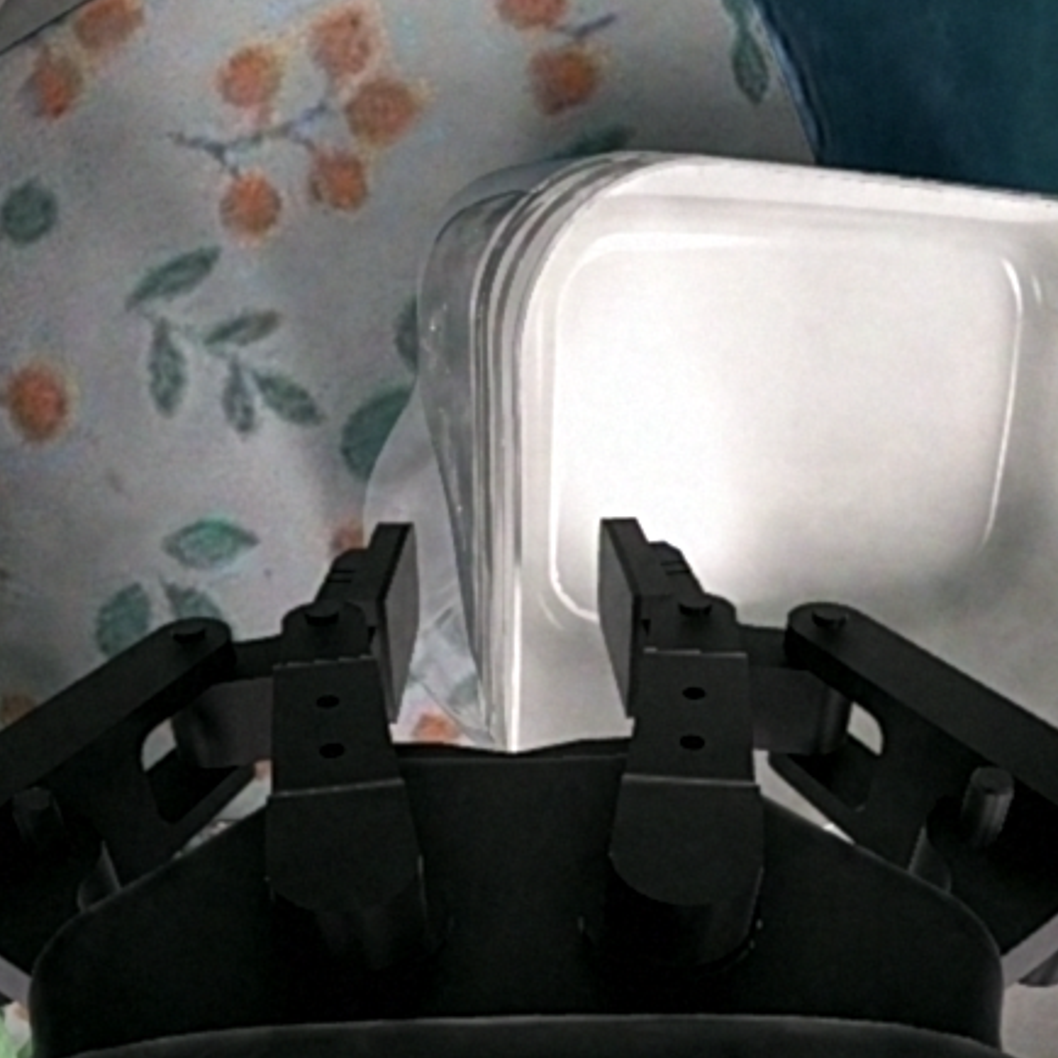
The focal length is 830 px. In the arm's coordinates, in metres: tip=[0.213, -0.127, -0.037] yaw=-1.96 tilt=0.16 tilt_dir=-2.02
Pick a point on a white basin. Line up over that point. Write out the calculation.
White basin: at (469, 235)
Going straight down, the gripper lands at: (480, 510)
Gap right in the picture ~ -0.001 m
Gap up in the picture ~ 0.062 m
Picture right, in the arm's axes = (cos(yaw), sin(yaw)) = (cos(-1.96), sin(-1.96)) = (-0.379, -0.925)
Picture up, in the arm's axes = (-sin(yaw), cos(yaw)) = (0.925, -0.379)
Move = gap right * picture right + gap up * picture up = -0.001 * (-0.379, -0.925) + 0.062 * (0.925, -0.379) = (0.058, -0.023) m
Goal = tip + move = (0.213, -0.127) + (0.058, -0.023) = (0.271, -0.150) m
Length of the move = sqrt(0.058**2 + (-0.023)**2) = 0.062 m
Lined up already (within 0.02 m)? 0.062 >= 0.02, so no
